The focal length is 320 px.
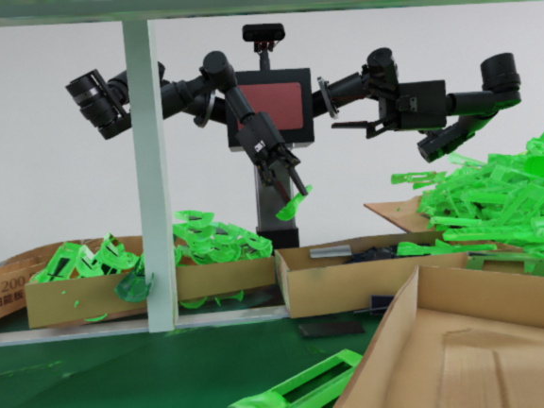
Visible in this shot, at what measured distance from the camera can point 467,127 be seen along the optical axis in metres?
0.867

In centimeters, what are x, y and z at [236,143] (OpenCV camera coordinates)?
(-12.9, -21.8, 113.8)

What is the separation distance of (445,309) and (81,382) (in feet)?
1.642

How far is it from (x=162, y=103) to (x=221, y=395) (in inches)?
26.22

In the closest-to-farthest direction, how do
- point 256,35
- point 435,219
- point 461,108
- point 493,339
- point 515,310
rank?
point 493,339, point 515,310, point 461,108, point 435,219, point 256,35

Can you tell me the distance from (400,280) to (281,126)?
0.759 meters

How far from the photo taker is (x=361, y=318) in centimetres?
51.0

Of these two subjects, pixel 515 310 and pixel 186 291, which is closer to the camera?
pixel 515 310

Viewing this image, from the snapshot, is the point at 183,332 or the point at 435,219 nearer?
the point at 183,332

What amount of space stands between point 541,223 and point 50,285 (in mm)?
836

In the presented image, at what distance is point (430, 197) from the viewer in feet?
3.857

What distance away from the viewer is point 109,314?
0.535 metres

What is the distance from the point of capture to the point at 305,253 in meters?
0.711

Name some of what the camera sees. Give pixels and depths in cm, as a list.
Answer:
- green housing [293, 210]: 71.7 cm

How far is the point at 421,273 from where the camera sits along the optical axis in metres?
0.485

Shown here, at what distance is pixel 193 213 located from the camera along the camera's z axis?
2.372ft

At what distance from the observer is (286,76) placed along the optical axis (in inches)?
44.79

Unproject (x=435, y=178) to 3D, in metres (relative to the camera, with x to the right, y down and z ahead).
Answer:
(0.654, -0.103, 1.274)
